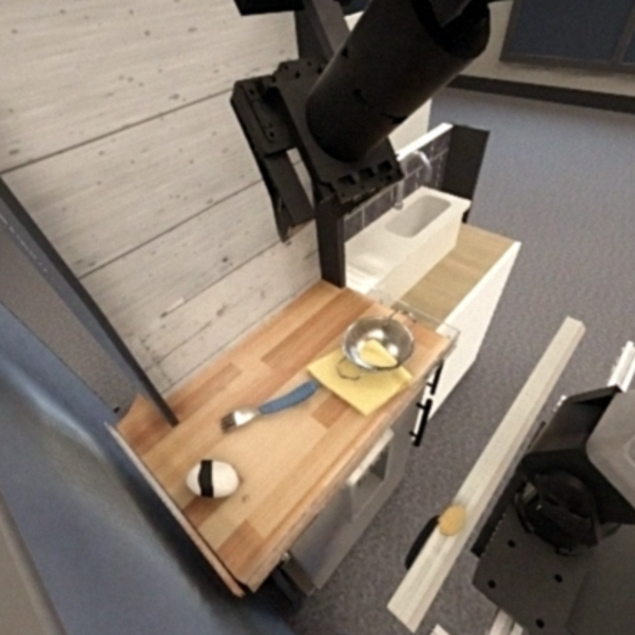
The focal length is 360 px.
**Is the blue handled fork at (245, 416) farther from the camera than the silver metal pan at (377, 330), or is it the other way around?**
silver metal pan

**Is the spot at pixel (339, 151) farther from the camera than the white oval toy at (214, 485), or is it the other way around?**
white oval toy at (214, 485)

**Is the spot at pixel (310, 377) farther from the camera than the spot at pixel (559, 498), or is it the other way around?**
spot at pixel (310, 377)

